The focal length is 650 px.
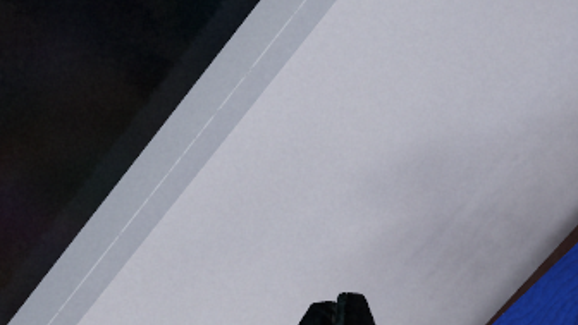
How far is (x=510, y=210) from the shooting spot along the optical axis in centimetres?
58.0

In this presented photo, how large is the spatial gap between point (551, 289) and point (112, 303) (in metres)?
0.333

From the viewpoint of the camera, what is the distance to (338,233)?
52.9cm

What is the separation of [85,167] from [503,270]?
1.277 feet

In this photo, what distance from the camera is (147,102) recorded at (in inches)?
19.43

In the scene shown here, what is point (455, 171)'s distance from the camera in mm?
537

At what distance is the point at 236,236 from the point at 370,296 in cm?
14.9

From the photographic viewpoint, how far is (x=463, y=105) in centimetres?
50.8

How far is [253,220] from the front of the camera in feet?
1.633

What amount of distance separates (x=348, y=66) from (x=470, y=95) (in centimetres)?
11.2

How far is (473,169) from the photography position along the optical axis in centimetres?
54.3

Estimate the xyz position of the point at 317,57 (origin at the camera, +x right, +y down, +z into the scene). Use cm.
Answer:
(2.0, -7.2, 45.1)

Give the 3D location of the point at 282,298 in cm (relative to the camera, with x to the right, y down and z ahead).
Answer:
(-0.4, 11.3, 54.3)

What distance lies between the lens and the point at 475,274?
0.606 m

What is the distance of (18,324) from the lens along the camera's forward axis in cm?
52.9

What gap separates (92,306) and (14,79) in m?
0.167

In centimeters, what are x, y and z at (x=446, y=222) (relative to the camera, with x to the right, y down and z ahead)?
(13.9, 5.3, 56.2)
